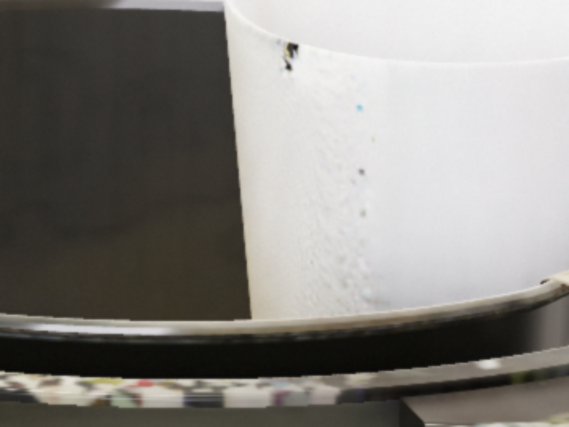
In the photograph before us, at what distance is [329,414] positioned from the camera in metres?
1.026

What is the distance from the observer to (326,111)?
1.124m

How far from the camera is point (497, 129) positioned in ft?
3.676

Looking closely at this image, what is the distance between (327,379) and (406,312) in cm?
2.6

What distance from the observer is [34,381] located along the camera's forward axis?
101.8 centimetres

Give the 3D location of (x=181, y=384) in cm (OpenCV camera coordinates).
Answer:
(-1.6, 2.6, 101.8)

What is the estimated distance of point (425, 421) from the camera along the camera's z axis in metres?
1.008

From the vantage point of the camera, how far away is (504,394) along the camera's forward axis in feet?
3.350

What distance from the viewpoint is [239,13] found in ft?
3.743

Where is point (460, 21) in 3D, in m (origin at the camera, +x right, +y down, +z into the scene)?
(0.032, -0.035, 1.196)

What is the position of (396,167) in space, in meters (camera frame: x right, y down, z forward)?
(0.019, -0.008, 1.123)

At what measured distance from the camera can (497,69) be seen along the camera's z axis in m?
1.116

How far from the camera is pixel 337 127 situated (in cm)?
112.4

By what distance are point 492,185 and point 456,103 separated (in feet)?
0.055

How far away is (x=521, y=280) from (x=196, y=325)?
0.374 feet
